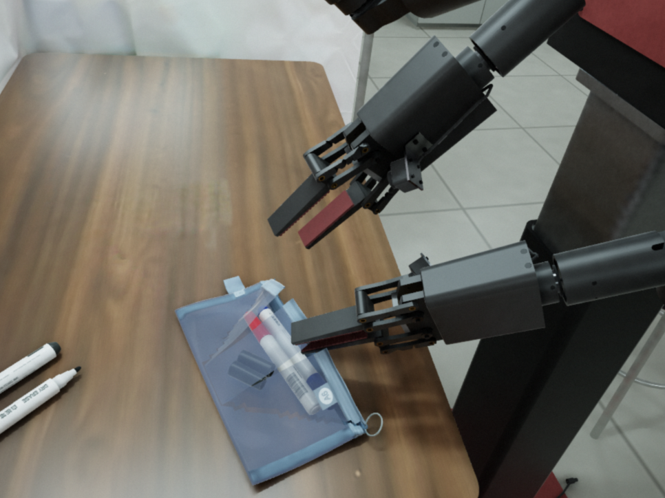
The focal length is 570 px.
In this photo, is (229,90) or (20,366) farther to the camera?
(229,90)

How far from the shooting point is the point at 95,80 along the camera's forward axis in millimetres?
1077

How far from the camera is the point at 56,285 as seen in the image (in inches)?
26.18

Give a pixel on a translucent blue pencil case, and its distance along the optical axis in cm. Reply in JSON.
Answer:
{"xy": [301, 405], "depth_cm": 55.3}

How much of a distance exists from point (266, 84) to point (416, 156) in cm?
69.7

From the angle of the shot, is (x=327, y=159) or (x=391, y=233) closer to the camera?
(x=327, y=159)

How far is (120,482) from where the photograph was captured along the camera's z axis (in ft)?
1.626

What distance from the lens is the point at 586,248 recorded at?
48.6 centimetres

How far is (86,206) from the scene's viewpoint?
0.784 m

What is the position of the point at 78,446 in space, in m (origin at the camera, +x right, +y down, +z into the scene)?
(-0.232, 0.180, 0.517)

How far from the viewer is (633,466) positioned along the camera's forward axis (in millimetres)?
1402

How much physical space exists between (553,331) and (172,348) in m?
0.503

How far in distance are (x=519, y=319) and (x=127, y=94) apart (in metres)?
0.844

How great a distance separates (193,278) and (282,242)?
133 millimetres

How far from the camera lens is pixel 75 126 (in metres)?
0.943

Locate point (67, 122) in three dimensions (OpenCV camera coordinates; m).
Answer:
(-0.445, -0.214, 0.951)

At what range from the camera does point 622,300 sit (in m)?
0.736

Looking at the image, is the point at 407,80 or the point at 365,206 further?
the point at 365,206
